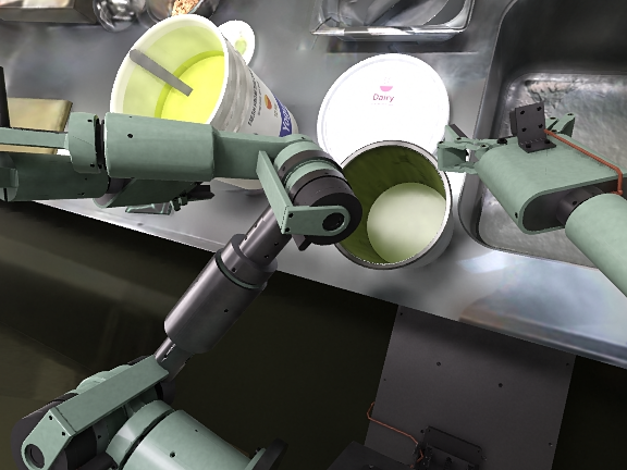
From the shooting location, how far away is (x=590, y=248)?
23.3 centimetres

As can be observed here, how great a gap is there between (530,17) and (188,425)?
37.11 inches

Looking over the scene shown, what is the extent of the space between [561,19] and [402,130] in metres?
0.41

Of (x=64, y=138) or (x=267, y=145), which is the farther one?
(x=267, y=145)

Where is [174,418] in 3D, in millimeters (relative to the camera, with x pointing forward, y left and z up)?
(450, 164, -221)

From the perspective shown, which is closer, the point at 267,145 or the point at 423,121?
the point at 267,145

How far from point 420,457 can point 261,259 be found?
99.2cm

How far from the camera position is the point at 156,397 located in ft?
1.62

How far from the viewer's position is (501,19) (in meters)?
0.65

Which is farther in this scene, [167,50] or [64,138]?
[167,50]

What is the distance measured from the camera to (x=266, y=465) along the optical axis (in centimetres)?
39.2

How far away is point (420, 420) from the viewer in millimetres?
1106

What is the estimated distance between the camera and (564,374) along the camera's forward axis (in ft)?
3.11

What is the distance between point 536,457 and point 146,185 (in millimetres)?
1195

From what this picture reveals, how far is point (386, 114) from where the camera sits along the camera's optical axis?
0.71 meters

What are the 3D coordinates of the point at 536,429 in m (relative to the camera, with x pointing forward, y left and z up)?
(0.961, -0.643, -0.558)

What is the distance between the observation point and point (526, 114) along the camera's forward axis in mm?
317
